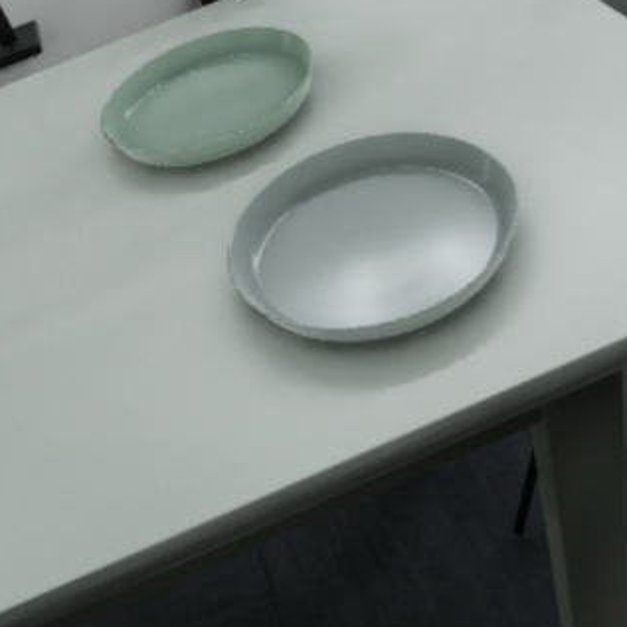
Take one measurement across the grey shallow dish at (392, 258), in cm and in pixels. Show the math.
Real size ~ 18.5 cm
Edge pixels: (233, 284), (518, 189)
Apparent size = sqrt((518 - 233)**2 + (284 - 189)**2) = 300 px
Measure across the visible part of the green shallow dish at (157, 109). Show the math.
Real size ~ 18.3 cm
Edge pixels: (103, 133), (312, 63)
Apparent size = sqrt((312 - 103)**2 + (133 - 63)**2) = 220 px
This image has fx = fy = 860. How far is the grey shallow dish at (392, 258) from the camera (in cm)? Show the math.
Distance = focal length * real size / apparent size = 860 * 18.5 / 300 = 53.0 cm
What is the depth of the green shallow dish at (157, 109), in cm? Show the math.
Distance = focal length * real size / apparent size = 860 * 18.3 / 220 = 71.5 cm
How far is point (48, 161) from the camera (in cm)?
74.0
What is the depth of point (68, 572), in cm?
43.6
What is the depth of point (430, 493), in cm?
127.2
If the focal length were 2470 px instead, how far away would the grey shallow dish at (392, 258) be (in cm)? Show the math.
Distance = focal length * real size / apparent size = 2470 * 18.5 / 300 = 152.3 cm
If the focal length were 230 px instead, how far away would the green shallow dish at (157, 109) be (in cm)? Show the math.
Distance = focal length * real size / apparent size = 230 * 18.3 / 220 = 19.1 cm
